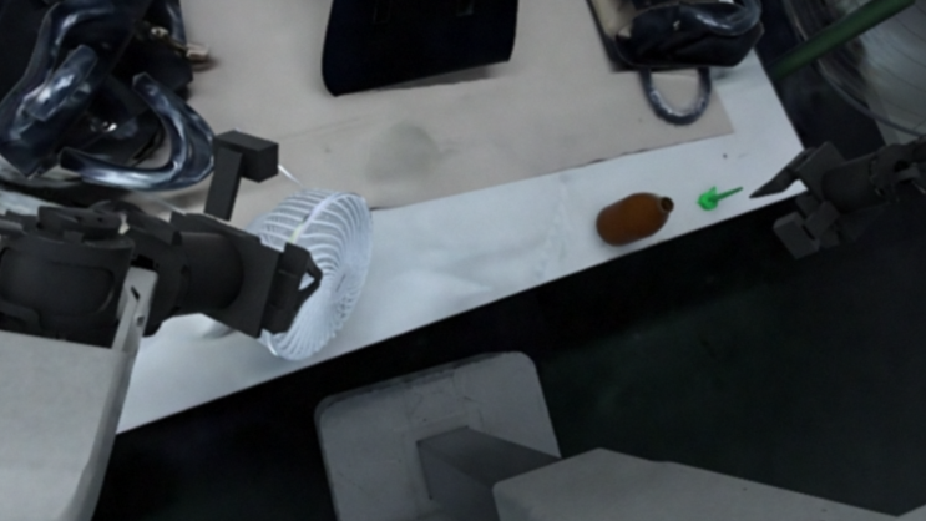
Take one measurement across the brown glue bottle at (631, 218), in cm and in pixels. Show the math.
Real size ≈ 11.5 cm
Edges: (597, 231), (674, 203)
Size in the image = √((674 - 597)² + (231 - 203)²) = 82 px
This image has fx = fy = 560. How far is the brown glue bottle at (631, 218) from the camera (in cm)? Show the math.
Depth = focal length · real size / size in the image = 560 · 11.5 / 82 = 78.5 cm
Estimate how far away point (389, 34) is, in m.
0.710
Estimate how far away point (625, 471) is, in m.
0.625
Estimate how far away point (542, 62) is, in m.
0.840
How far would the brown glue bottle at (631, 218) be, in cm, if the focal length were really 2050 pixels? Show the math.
Depth = focal length · real size / size in the image = 2050 · 11.5 / 82 = 287.5 cm
